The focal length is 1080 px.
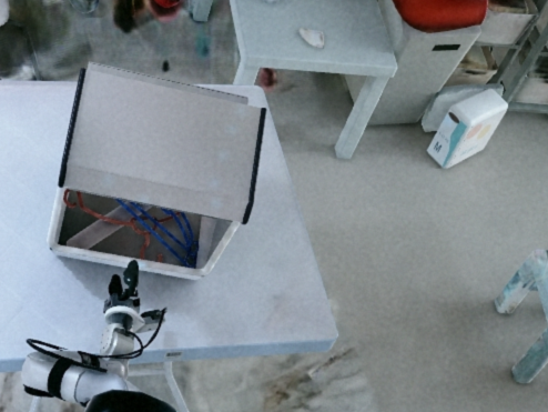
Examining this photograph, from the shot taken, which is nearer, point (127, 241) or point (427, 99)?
point (127, 241)

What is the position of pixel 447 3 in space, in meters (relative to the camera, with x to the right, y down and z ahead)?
(0.555, -0.645, 3.468)

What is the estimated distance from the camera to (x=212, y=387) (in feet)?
10.135

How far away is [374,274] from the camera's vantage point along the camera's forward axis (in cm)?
350.3

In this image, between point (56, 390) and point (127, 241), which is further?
point (127, 241)

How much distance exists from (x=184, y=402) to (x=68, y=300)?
0.766m

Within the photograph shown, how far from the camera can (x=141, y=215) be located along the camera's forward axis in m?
2.456

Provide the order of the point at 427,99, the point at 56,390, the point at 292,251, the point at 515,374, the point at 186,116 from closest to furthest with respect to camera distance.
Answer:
the point at 56,390 → the point at 186,116 → the point at 292,251 → the point at 515,374 → the point at 427,99

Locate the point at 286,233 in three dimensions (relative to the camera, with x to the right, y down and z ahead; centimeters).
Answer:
(3.0, 6.5, 255.0)

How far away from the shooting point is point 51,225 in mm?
2137

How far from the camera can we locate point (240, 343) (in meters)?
2.323

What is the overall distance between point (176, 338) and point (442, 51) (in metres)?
1.645

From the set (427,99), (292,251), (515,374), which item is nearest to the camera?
(292,251)

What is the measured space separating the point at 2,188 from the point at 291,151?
150.0 cm

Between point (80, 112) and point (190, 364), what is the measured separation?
4.286 ft

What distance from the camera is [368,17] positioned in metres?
3.556

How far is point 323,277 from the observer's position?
3441 mm

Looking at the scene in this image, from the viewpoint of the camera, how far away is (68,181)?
6.450 ft

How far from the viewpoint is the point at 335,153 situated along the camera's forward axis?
12.434ft

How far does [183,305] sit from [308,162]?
1468 mm

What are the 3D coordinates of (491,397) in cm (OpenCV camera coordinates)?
(66.4, 58.1, 333.3)

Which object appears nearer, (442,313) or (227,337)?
(227,337)

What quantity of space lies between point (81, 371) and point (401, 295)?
1.782m
